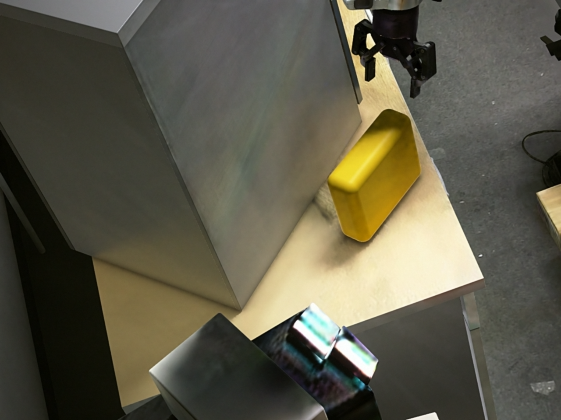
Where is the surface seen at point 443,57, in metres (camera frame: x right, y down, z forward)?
(0.461, -0.431, 3.798)

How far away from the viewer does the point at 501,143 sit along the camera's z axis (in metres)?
3.56

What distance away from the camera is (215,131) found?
2076mm

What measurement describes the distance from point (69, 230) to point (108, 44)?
0.66 metres

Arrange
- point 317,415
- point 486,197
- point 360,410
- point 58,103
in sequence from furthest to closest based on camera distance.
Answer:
1. point 486,197
2. point 58,103
3. point 360,410
4. point 317,415

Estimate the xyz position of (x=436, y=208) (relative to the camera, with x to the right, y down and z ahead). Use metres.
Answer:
(0.273, -0.003, 2.356)

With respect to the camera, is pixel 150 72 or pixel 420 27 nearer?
pixel 150 72

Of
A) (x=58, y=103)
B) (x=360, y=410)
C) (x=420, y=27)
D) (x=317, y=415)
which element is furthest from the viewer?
(x=420, y=27)

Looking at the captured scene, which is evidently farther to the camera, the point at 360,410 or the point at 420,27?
the point at 420,27

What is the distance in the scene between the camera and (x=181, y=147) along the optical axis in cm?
200.6

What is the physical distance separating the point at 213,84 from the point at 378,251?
1.561 ft

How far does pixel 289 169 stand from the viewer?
91.27 inches

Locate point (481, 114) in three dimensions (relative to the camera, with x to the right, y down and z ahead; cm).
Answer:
(54.4, -25.9, 363.7)

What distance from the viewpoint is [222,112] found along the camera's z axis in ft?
6.82

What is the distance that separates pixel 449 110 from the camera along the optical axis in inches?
144.53

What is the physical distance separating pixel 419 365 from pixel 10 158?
1.89m

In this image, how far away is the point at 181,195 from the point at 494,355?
132.7 cm

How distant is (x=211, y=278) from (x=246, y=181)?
186mm

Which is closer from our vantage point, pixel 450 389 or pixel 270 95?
pixel 270 95

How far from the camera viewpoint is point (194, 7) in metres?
1.94

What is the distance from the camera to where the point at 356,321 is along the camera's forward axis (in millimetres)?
2246

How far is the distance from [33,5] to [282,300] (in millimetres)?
712

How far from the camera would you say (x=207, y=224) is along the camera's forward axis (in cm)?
213.2
